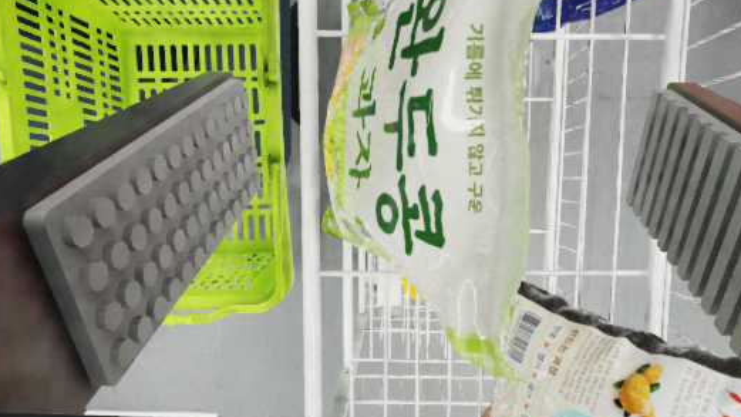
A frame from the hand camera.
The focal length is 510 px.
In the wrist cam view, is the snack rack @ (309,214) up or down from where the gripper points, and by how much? 13 centimeters down.
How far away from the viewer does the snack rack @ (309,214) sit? Around 35 centimeters.
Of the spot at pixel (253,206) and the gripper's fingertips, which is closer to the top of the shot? The gripper's fingertips.
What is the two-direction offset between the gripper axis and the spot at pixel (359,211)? 3 centimeters left, 7 centimeters down.
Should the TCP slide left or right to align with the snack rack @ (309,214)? Left.
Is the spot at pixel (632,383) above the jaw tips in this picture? No.
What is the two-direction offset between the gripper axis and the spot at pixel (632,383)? 10 centimeters right, 16 centimeters down.
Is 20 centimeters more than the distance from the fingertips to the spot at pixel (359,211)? Yes.
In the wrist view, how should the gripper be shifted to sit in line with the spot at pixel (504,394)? 5 centimeters right, 22 centimeters down.
